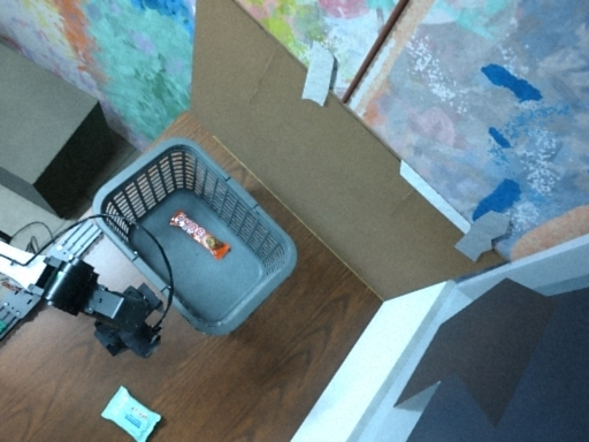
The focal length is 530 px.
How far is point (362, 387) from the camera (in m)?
1.192
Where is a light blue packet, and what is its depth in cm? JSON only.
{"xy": [132, 420], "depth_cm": 131.8}
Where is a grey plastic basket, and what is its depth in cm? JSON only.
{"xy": [235, 275], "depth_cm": 146.3}
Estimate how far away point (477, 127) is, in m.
0.791
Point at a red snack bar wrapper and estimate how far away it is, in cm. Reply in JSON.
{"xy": [209, 244], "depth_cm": 145.5}
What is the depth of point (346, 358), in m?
1.478
